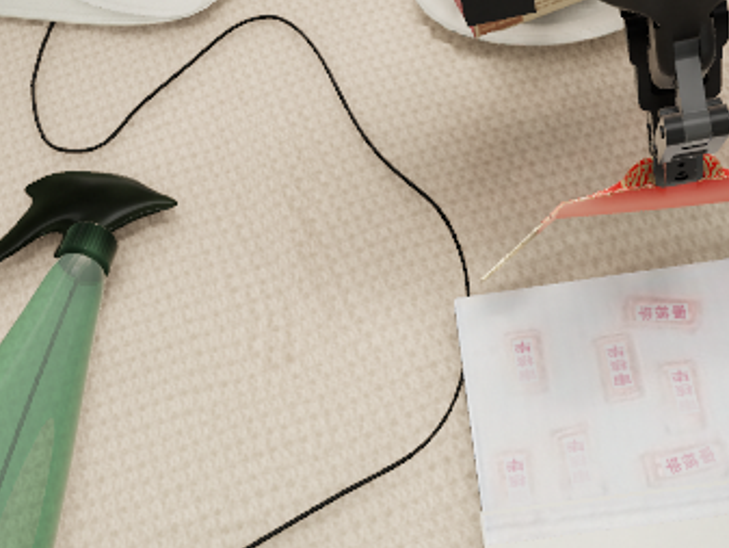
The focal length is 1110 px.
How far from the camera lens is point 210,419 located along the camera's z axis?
0.608 metres

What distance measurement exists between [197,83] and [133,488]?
305 millimetres

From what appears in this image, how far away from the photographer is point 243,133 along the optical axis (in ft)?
2.417

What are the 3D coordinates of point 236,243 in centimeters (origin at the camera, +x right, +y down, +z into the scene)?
(-7.8, -1.8, 68.1)

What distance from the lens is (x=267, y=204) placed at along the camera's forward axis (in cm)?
69.6

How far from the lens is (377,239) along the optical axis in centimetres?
66.6

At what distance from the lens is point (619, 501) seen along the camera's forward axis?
532mm

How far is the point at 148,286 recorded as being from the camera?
67.1 centimetres

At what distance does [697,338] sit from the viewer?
0.581 metres

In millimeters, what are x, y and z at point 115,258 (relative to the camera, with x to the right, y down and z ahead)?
(-153, -8, 689)

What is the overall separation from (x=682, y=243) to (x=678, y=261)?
0.013m

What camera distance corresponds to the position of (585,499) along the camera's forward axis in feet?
1.758

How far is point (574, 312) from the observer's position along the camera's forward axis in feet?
1.977

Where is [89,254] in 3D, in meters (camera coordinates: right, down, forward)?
(-0.161, -0.011, 0.658)

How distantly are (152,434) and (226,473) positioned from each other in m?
0.051
